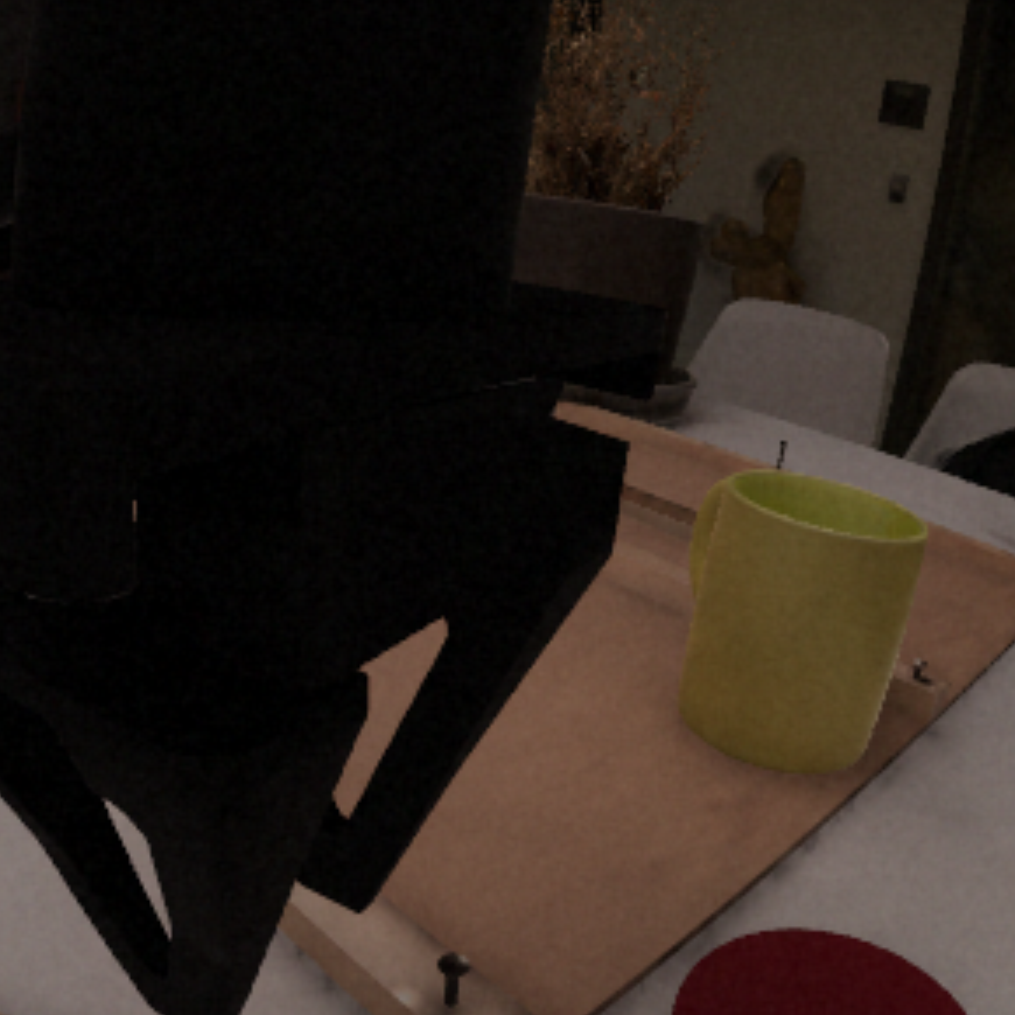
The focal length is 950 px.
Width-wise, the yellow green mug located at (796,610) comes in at 8 centimetres.
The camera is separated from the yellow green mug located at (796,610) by 31 centimetres.
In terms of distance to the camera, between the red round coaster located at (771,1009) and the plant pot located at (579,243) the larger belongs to the plant pot.
